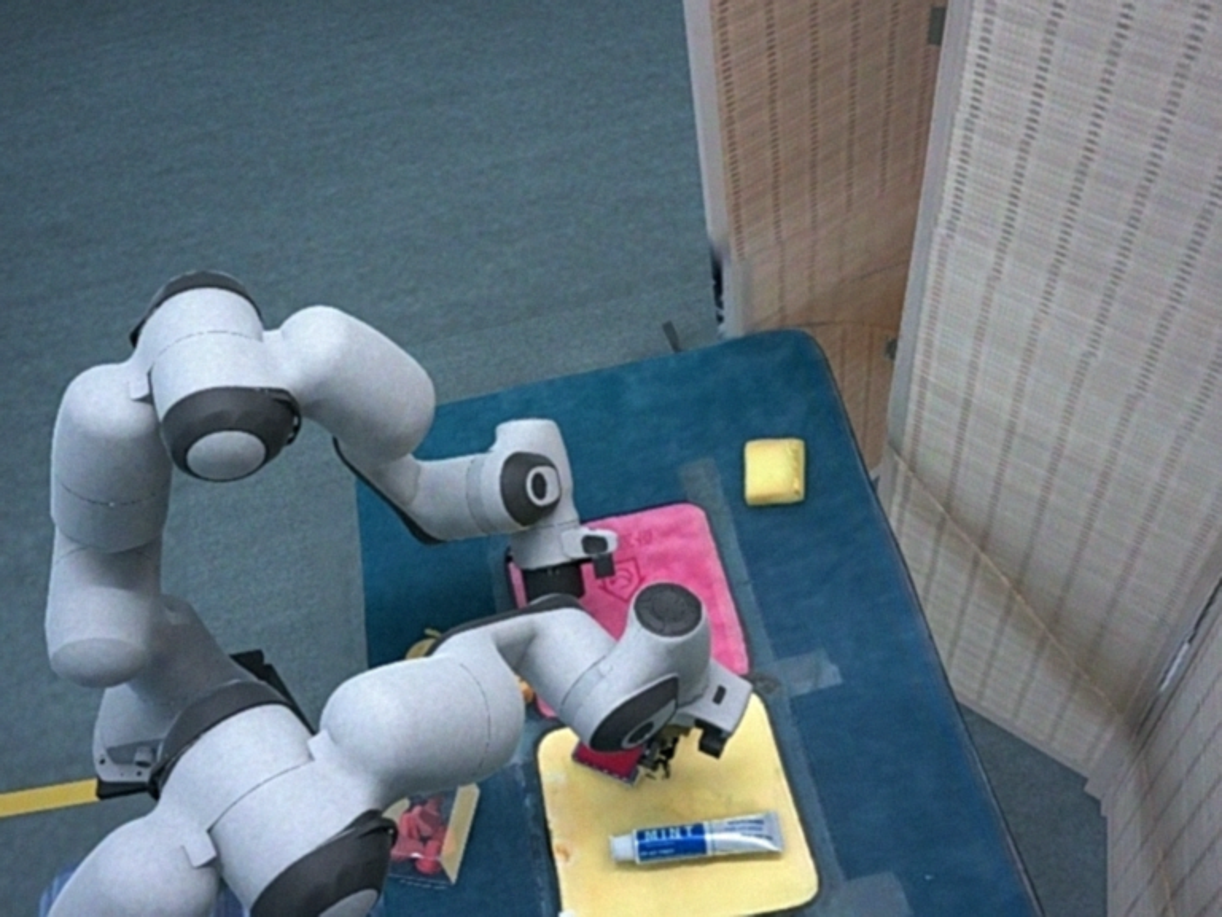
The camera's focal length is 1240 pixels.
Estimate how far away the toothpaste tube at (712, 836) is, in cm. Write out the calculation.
Physical size ≈ 17.3 cm
Edges: (631, 844), (781, 830)
Size in pixels = √((781 - 631)² + (844 - 830)²) = 151 px
Depth = focal length × physical size / size in pixels = 1240 × 17.3 / 151 = 142.1 cm
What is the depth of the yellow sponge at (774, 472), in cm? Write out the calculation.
Physical size ≈ 8.1 cm
Edges: (746, 472), (803, 472)
Size in pixels = 803 - 746 = 57 px
Depth = focal length × physical size / size in pixels = 1240 × 8.1 / 57 = 176.2 cm
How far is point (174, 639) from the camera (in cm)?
137.6
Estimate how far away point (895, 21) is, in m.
1.75
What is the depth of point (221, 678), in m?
1.50
